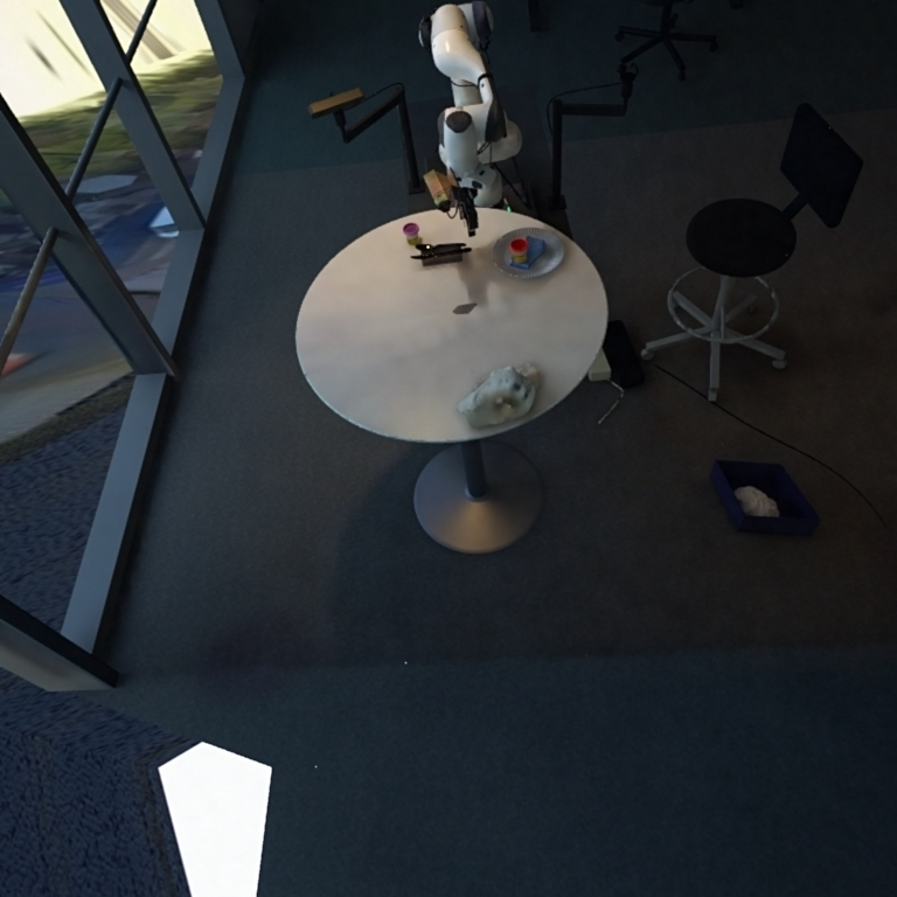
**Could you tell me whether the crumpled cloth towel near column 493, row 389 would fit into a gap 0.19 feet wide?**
No

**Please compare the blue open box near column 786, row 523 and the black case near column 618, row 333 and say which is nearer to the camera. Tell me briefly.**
Closer: the blue open box

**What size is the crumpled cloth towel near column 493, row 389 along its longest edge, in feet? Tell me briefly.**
Roughly 0.8 feet at its longest.

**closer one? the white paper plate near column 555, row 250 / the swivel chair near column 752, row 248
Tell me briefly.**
That would be the white paper plate.

